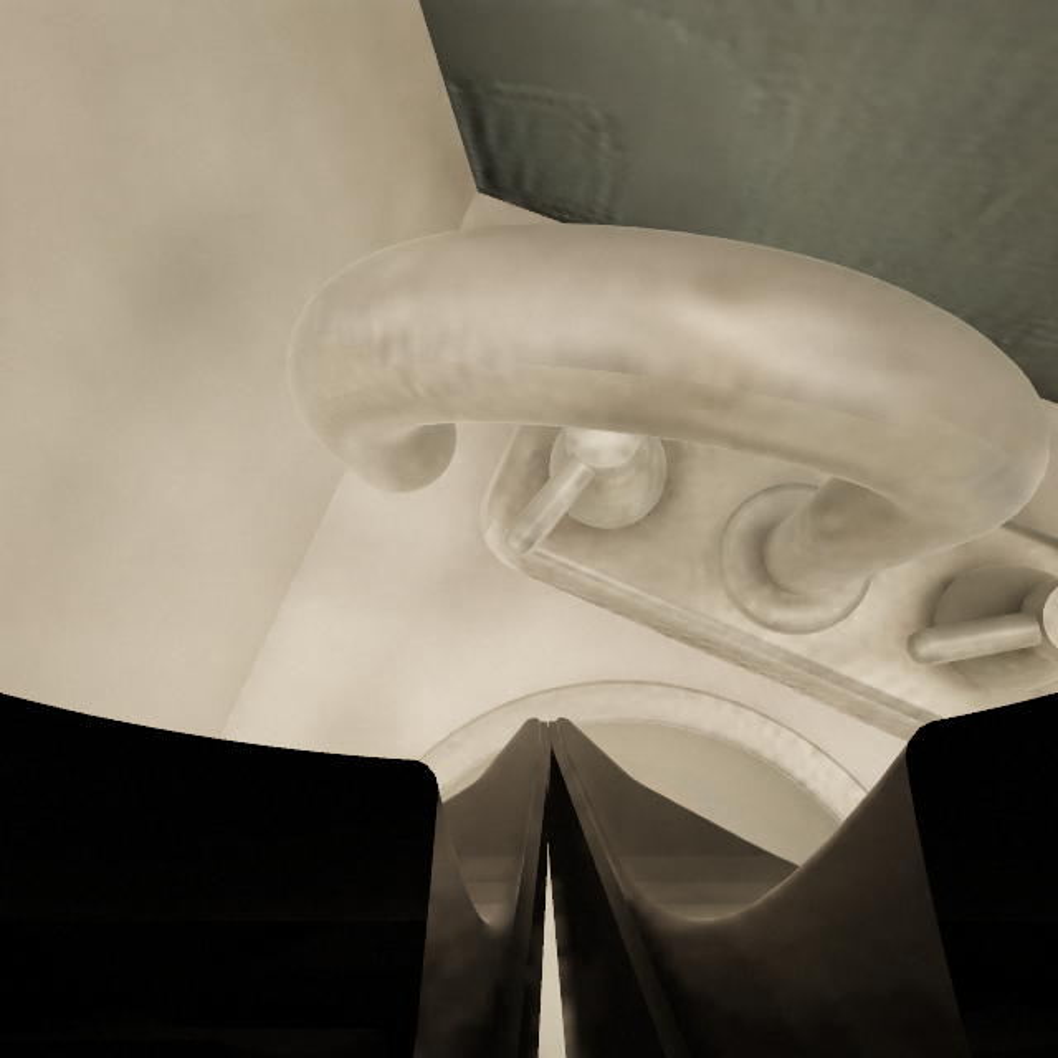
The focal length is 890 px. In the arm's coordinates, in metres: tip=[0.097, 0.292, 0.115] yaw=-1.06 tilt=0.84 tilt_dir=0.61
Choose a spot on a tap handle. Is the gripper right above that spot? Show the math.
Tap handle: pixel (996, 619)
Spot straight below the gripper: (582, 704)
Error right in the image ≈ 0.083 m
Error up in the image ≈ 0.019 m
Image right, in the arm's axes = (cos(yaw), sin(yaw)) = (cos(-1.06), sin(-1.06)) = (0.489, -0.872)
Image up, in the arm's axes = (-sin(yaw), cos(yaw)) = (0.872, 0.489)
Move = error right × image right + error up × image up = 0.083 × (0.489, -0.872) + 0.019 × (0.872, 0.489) = (0.057, -0.063) m
Goal = tip + move = (0.097, 0.292) + (0.057, -0.063) = (0.154, 0.229) m
Length of the move = √(0.057² + (-0.063)²) = 0.085 m
Lined up (within 0.02 m)? 0.085 ≥ 0.02, so no
